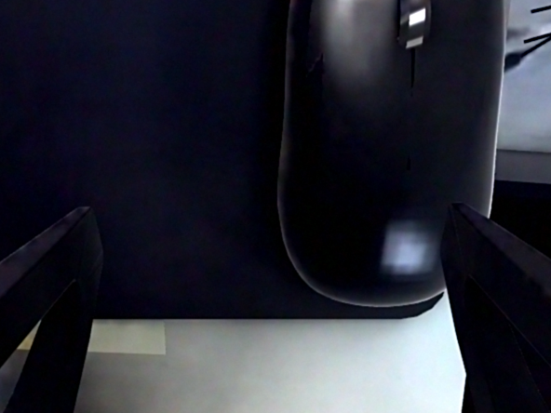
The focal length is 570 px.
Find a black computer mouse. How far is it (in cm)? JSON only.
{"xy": [379, 196], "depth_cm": 13.8}
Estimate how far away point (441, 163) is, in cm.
13.6
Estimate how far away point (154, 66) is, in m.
0.168
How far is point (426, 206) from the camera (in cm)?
13.8
